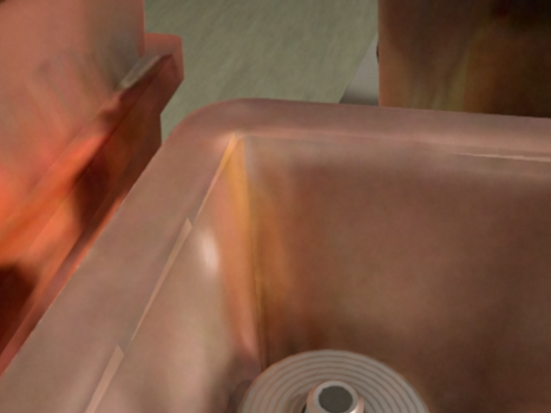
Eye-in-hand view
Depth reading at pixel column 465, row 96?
Measured from the camera, pixel column 465, row 96 is 5.7 in away.
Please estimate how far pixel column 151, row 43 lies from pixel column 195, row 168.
distance from pixel column 151, row 43 to pixel column 195, row 168 is roughly 10.7 in
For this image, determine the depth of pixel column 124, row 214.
In this image, the depth of pixel column 124, row 214 is roughly 3.1 in.
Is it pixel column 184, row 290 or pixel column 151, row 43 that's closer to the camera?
Depth-wise, of pixel column 184, row 290 and pixel column 151, row 43, the nearer is pixel column 184, row 290.
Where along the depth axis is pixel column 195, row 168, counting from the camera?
The depth at pixel column 195, row 168 is 3.5 in.
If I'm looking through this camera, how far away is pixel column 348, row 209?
In camera coordinates, pixel column 348, row 209 has a depth of 4.0 in.
